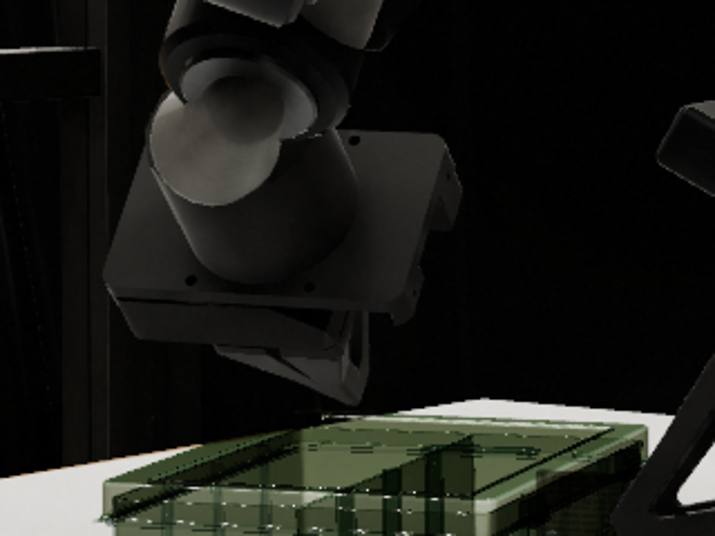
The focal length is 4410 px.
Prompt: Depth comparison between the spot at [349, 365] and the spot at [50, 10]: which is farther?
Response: The spot at [50, 10]

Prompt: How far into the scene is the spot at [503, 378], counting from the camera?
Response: 3.00 m

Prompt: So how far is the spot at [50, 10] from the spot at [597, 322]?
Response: 0.50 m

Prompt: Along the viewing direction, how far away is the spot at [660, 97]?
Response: 2.94 m

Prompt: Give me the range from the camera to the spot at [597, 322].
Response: 2.98 m

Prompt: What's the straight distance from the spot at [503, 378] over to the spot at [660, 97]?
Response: 0.22 m

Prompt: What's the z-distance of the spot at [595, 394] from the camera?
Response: 2.98 m

